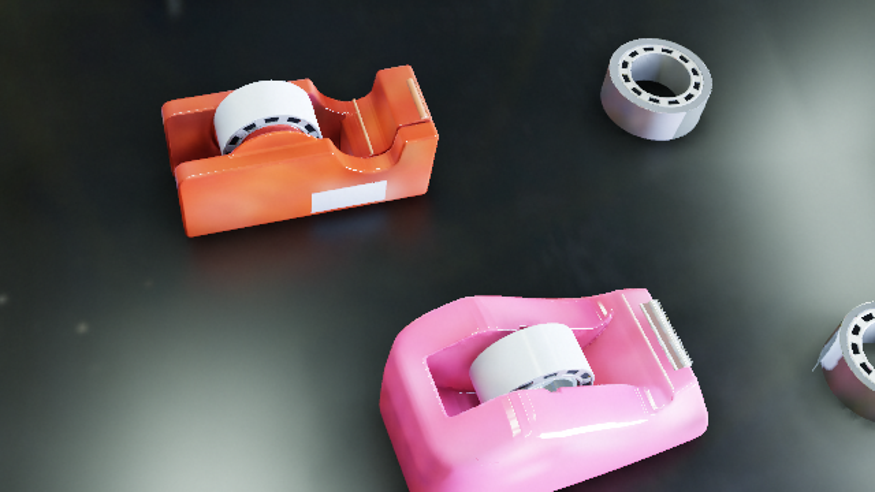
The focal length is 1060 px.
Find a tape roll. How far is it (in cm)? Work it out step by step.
Location: (643, 63)
Endpoints: (607, 73), (705, 105)
Span in the image = √((705 - 607)² + (105 - 73)²) = 103 px
Physical span ≈ 4.1 cm
Depth = focal length · physical span / span in the image = 1060 · 4.1 / 103 = 42.2 cm
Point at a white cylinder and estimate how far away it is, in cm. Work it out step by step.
Location: (558, 358)
Endpoints: (469, 370), (582, 351)
Span in the image = √((582 - 469)² + (370 - 351)²) = 115 px
Physical span ≈ 3.5 cm
Depth = focal length · physical span / span in the image = 1060 · 3.5 / 115 = 32.3 cm
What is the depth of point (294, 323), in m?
0.367
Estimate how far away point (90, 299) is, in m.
0.364
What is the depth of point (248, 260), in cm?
38.0
